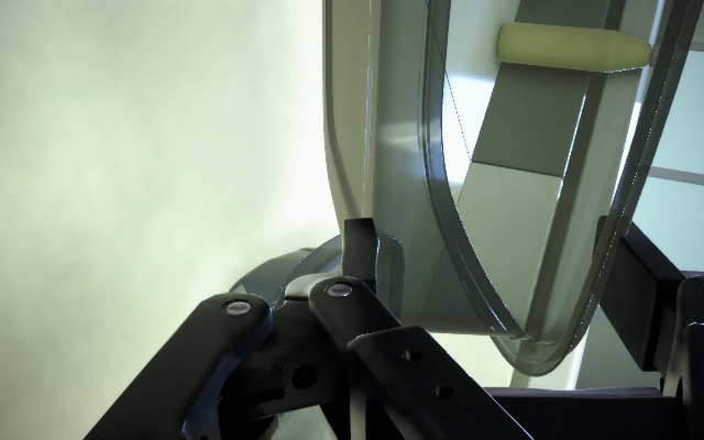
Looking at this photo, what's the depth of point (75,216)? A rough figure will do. 0.24 metres.
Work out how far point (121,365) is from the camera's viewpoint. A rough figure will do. 0.28 metres.
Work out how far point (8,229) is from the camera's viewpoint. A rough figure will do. 0.22 metres.
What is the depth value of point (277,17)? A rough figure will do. 0.34 metres.
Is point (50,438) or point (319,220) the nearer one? Point (50,438).
